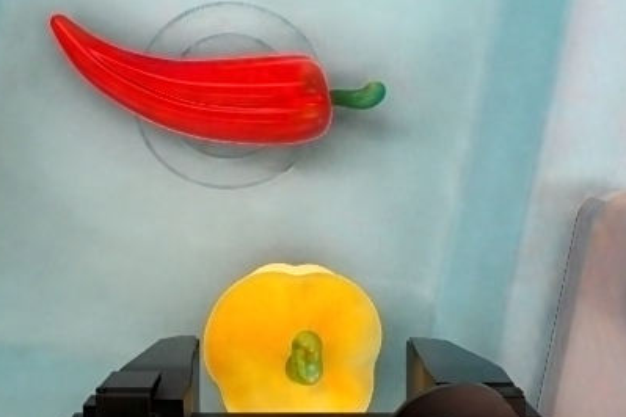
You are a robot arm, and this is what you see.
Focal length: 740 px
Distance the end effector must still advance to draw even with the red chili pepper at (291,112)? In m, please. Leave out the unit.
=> 0.022
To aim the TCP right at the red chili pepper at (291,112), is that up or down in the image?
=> up
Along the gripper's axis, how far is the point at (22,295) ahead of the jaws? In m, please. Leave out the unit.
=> 0.047
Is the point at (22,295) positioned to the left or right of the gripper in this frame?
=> left
